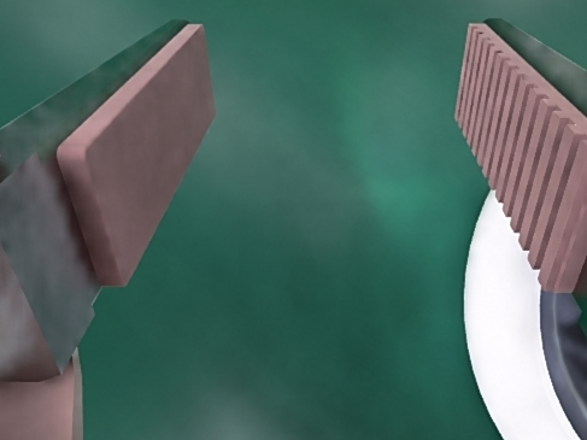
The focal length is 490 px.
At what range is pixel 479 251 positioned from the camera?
0.16 metres

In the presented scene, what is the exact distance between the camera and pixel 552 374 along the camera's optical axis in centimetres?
15.9

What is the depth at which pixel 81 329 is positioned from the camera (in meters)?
0.06

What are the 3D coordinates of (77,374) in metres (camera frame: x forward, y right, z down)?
(0.057, -0.024, 0.017)

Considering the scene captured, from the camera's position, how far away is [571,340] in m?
0.17

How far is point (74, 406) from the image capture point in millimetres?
52

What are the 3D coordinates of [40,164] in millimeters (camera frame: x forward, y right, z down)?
(50, -24, -6)

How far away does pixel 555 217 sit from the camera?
5.8cm

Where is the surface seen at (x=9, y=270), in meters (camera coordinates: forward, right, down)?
(0.046, -0.025, 0.004)

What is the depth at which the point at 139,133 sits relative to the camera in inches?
2.64

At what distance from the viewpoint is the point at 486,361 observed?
0.530 ft

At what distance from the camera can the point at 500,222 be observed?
160 millimetres

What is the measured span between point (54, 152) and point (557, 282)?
0.192ft
